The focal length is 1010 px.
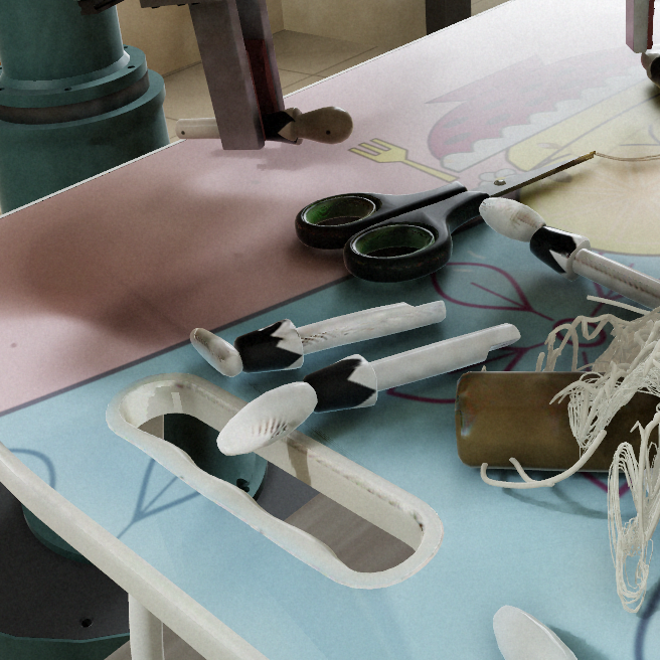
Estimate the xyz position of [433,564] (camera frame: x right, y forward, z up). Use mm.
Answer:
(22, 234, -51)

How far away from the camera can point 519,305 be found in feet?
1.054

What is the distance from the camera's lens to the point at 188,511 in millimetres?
252

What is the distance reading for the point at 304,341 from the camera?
296 mm

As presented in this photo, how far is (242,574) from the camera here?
0.234m

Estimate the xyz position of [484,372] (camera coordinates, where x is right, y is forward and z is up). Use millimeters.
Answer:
(38, 262, -10)

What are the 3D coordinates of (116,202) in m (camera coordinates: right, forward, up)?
(-0.088, 0.409, 0.052)

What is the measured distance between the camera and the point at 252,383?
296 mm

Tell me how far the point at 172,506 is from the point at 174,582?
0.081ft

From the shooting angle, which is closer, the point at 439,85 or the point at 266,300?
the point at 266,300

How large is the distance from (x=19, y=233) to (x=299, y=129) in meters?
0.120

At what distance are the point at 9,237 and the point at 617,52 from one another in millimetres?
319

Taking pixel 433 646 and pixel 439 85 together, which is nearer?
pixel 433 646

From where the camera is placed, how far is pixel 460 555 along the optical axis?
0.236 meters

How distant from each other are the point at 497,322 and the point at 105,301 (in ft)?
0.427

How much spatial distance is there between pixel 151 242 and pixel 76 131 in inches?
16.50

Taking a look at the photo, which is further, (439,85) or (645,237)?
(439,85)

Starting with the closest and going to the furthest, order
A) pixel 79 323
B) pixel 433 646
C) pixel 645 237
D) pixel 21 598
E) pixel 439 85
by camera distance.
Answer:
pixel 433 646, pixel 79 323, pixel 645 237, pixel 439 85, pixel 21 598

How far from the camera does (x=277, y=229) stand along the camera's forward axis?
37.7 cm

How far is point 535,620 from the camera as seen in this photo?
8.08 inches

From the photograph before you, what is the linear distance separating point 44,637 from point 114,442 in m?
0.663

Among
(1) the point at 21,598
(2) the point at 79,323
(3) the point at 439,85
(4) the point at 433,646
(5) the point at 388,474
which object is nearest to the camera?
(4) the point at 433,646

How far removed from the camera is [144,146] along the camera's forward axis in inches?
31.59
